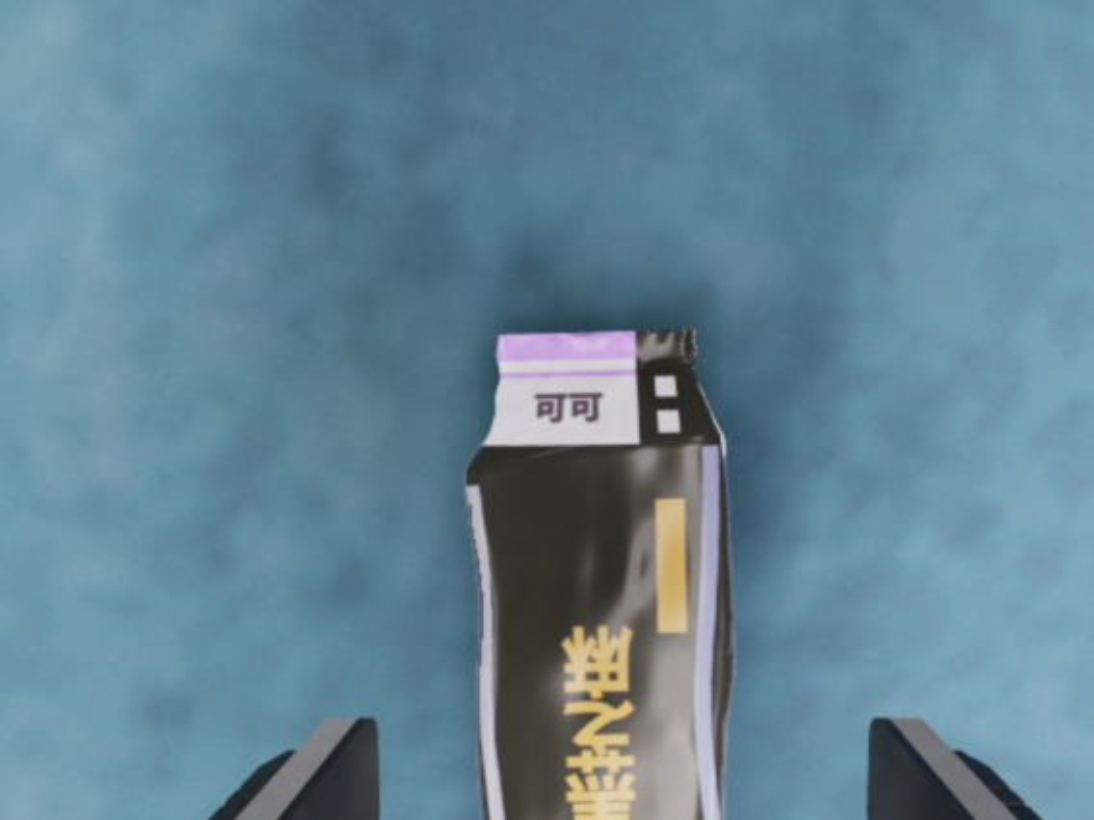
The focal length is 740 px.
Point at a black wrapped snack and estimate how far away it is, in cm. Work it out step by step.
Pixel: (648, 655)
Endpoints: (476, 684), (735, 673)
Apparent span = sqrt((735 - 476)**2 + (684 - 673)**2) = 259 px
Physical span ~ 5.2 cm
Depth = focal length * physical span / apparent span = 740 * 5.2 / 259 = 14.9 cm
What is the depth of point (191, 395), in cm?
17.9
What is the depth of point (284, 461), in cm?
18.0
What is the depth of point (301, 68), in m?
0.174
